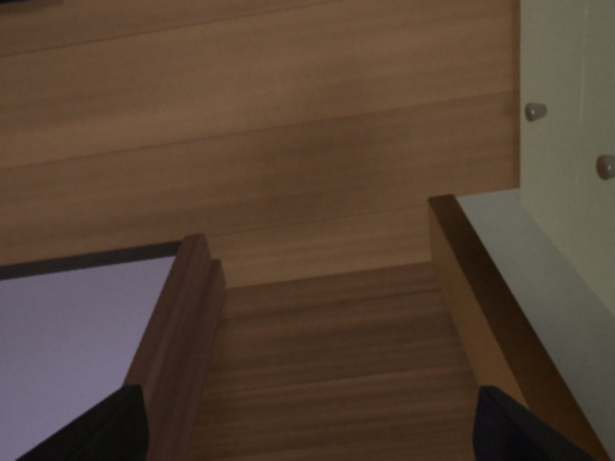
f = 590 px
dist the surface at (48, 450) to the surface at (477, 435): 0.074 metres.
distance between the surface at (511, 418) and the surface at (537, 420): 0.004 metres.
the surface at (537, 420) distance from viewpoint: 0.092 metres.
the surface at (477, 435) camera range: 0.111 metres.
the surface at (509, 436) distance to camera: 0.092 metres.
